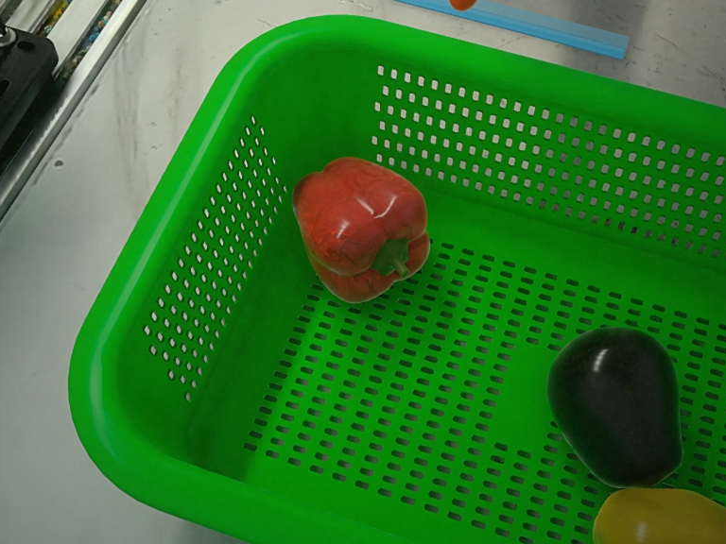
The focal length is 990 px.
Q1. Distance of the green plastic basket located at 168,450 from the lens?
(a) 6.5 inches
(b) 3.9 inches
(c) 17.3 inches
(d) 10.6 inches
A1. c

Q2. Tell me the distance from the camera to the spot at pixel 654,71.
(a) 15.0 inches
(b) 23.9 inches
(c) 9.4 inches
A2. b

Q3. In terms of distance from the camera, does the dark avocado located at 632,372 exceed the spot at pixel 543,280?
(a) No
(b) Yes
A3. a

